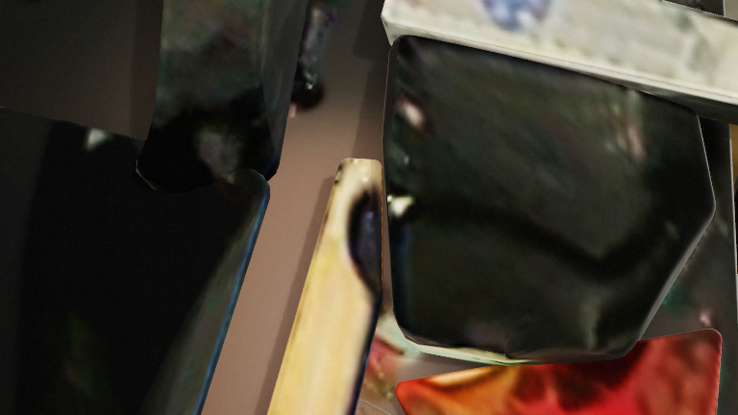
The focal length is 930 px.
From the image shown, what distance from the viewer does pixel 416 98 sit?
37.6 centimetres

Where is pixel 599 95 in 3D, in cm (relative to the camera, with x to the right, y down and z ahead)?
(9.1, -4.4, 36.6)

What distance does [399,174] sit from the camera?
0.359 m

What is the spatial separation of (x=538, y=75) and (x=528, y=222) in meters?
0.068

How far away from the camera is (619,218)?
13.08 inches

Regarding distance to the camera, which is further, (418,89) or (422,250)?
(418,89)

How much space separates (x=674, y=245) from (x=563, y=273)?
40 millimetres

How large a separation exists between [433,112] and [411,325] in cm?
8.8

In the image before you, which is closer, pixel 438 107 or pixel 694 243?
pixel 694 243

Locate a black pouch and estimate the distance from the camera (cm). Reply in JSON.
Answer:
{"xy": [594, 246], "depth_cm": 33.1}

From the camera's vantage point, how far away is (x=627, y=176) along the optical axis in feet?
1.123

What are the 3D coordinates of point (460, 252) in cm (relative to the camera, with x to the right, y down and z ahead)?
(3.4, 1.7, 34.6)

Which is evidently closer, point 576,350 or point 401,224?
point 576,350

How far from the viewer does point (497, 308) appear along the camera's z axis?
0.341 metres

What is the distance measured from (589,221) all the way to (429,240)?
0.194 ft

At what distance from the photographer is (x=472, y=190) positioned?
1.151 ft

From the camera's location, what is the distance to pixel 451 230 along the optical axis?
348 mm

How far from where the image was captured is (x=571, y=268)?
0.333 meters
